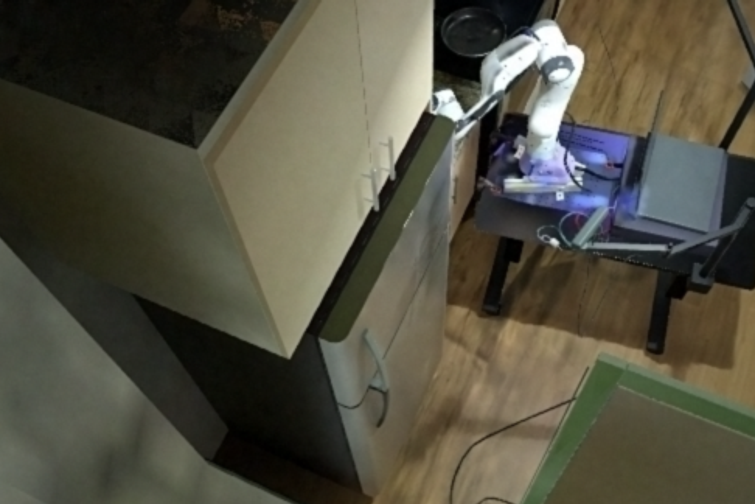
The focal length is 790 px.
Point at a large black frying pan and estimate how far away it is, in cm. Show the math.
Pixel: (474, 36)
Endpoints: (441, 33), (506, 33)
Apparent size = 506 - 441 = 65 px
Real size ≈ 27.4 cm
Distance from the camera = focal length × real size / apparent size = 790 × 27.4 / 65 = 333.0 cm
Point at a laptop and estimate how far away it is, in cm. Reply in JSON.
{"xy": [690, 167], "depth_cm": 308.3}
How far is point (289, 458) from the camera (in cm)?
346.5
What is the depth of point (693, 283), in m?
2.99
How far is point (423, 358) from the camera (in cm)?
315.1
